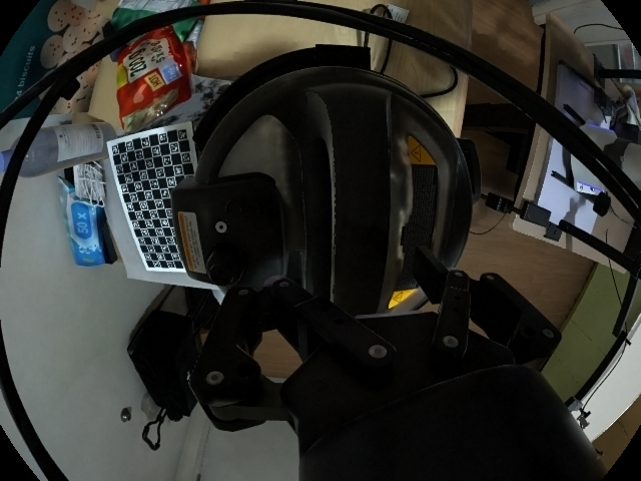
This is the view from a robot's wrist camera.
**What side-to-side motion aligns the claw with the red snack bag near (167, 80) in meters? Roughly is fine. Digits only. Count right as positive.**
-0.26

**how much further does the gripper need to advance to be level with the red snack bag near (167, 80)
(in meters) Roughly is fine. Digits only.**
0.24

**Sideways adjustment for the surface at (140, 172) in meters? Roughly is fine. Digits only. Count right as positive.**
-0.34

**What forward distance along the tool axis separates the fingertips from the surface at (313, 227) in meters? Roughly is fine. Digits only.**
0.02

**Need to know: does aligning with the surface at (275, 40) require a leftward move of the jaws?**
Yes

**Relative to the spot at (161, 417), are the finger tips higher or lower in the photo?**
Higher

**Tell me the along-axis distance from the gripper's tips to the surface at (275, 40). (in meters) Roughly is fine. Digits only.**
0.30

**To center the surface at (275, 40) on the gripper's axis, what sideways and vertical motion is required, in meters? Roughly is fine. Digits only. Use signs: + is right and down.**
[-0.09, -0.27]

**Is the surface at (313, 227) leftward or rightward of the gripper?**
left

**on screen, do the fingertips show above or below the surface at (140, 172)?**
Below

